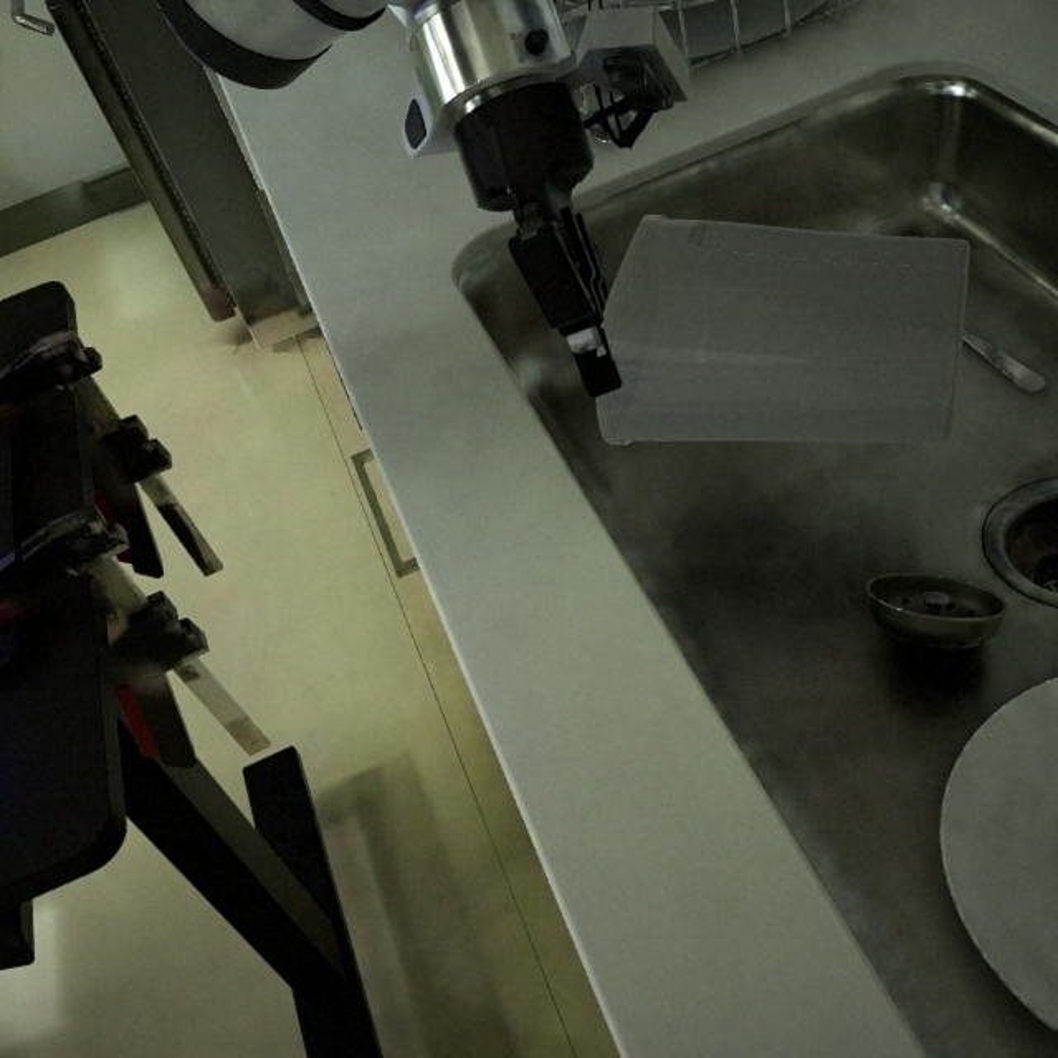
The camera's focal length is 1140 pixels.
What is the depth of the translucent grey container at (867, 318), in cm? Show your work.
Real size: about 20.1 cm
Edges: (600, 326), (960, 355)
Size in pixels = sqrt((960 - 600)^2 + (355 - 326)^2) = 361 px
Distance = focal length * real size / size in pixels = 1140 * 20.1 / 361 = 63.5 cm
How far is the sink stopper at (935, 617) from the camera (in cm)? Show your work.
Real size: about 7.1 cm
Edges: (871, 617), (1003, 617)
Size in pixels = 1003 - 871 = 132 px
Distance = focal length * real size / size in pixels = 1140 * 7.1 / 132 = 61.3 cm
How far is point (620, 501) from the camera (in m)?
0.818
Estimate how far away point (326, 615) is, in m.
1.804
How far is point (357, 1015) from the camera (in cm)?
124.3
